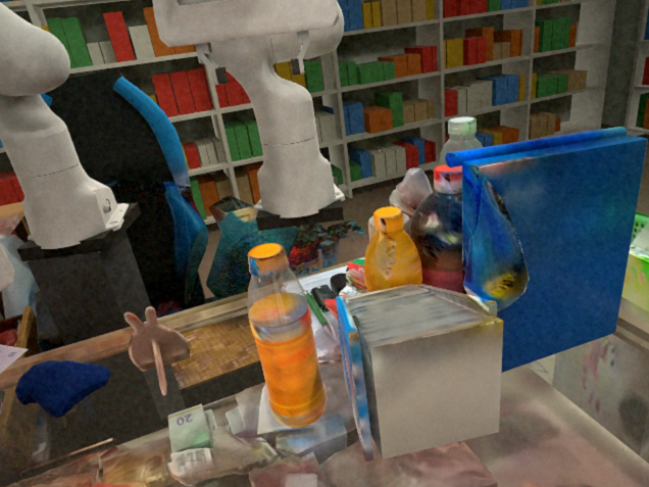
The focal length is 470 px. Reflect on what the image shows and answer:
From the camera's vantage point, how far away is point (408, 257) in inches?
19.80

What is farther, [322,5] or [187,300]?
[187,300]

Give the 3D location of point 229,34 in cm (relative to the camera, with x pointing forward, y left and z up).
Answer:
(52.3, 10.6, 23.2)

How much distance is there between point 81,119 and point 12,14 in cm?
83.0

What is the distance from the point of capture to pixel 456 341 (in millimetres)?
422

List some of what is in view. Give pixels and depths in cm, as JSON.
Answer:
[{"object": "box", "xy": [409, 336], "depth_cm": 41.7}, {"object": "blue rectangular block", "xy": [576, 263], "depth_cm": 52.3}, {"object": "orange drink bottle", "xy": [270, 301], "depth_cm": 45.2}, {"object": "blue cloth", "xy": [67, 380], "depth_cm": 61.2}]

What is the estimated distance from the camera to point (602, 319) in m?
0.573

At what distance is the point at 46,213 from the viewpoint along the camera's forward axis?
906mm

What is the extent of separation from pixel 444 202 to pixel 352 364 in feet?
0.689

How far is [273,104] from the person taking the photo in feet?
2.746

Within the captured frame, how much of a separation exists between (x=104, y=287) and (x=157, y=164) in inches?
30.30

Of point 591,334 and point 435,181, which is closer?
point 435,181

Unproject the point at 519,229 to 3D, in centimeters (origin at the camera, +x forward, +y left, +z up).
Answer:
(48.0, -20.3, 1.5)

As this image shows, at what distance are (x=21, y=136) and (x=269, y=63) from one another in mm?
458

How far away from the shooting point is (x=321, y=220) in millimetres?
926

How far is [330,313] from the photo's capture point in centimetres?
69.5

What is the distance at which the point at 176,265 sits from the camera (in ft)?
5.448

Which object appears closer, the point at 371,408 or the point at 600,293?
the point at 371,408
